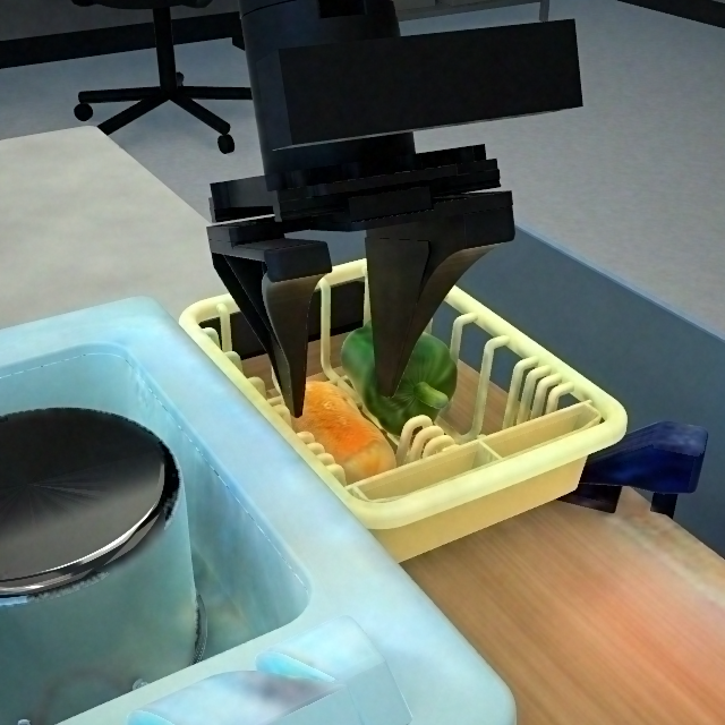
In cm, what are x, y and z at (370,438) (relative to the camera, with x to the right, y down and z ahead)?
(0.4, 3.2, 41.4)

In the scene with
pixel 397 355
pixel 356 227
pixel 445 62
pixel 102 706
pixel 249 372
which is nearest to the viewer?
pixel 102 706

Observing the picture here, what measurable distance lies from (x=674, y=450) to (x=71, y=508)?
0.241m

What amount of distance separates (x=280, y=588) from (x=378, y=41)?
160mm

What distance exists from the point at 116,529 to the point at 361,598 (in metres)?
0.070

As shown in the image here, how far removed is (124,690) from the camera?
0.291 metres

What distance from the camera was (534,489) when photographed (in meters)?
0.400

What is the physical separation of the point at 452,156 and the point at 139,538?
0.169 meters

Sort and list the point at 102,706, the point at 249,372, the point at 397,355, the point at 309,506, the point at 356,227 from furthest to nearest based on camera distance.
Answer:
the point at 249,372
the point at 397,355
the point at 356,227
the point at 309,506
the point at 102,706

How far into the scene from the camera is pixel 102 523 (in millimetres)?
279

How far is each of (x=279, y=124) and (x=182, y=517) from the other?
0.118m

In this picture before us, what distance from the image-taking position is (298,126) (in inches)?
10.57

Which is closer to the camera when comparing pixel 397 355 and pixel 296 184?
pixel 296 184

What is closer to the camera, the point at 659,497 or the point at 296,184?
the point at 296,184

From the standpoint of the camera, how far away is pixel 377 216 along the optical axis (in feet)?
1.084

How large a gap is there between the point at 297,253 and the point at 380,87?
2.66 inches

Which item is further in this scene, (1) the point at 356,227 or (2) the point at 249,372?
(2) the point at 249,372

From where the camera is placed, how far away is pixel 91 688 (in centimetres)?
28.3

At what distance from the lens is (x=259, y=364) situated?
1.830ft

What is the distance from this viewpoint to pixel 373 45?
272 millimetres

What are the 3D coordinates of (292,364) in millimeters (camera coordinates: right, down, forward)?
(-27, 1, 393)

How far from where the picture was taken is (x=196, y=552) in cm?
36.2

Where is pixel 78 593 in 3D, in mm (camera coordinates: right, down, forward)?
(-75, 61, 265)
